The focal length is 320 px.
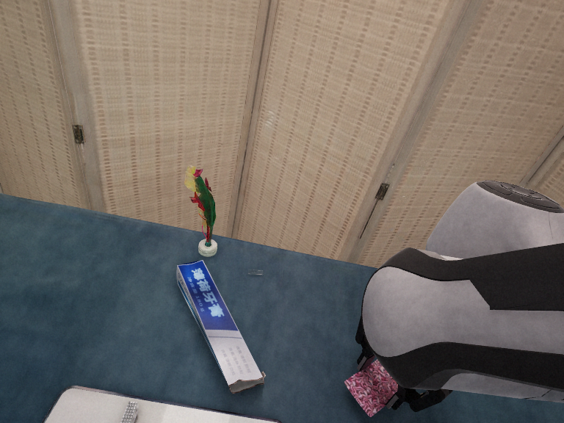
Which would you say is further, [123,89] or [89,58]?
[123,89]

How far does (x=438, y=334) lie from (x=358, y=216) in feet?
2.50

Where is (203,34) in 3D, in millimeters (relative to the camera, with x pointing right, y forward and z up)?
(-204, 826, 458)

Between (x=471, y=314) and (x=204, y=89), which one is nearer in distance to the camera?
(x=471, y=314)

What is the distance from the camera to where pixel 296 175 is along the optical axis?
1.03 metres

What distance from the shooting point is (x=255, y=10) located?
875mm

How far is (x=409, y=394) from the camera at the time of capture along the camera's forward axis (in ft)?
1.38

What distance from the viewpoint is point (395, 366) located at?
217 millimetres

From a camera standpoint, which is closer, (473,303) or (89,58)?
(473,303)

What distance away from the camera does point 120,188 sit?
0.94 m

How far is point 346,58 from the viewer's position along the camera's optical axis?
79.9cm

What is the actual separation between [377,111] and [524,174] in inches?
21.14

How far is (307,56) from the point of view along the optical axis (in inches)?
34.09

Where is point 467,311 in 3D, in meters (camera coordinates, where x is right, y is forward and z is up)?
(0.098, 0.170, -0.053)

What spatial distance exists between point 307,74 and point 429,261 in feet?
2.58

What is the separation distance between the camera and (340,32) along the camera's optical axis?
2.583 feet

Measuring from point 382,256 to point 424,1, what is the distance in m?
0.69
